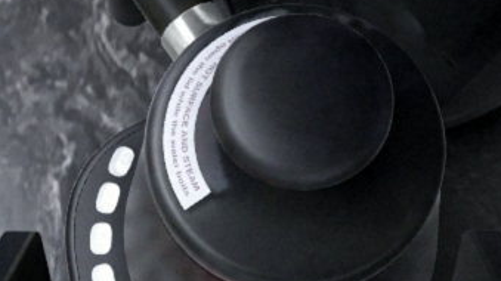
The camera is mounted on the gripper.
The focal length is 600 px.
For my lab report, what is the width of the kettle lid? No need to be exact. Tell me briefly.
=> About 7 cm.
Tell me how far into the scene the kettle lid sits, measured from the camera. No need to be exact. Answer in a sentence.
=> I'd estimate 11 cm.
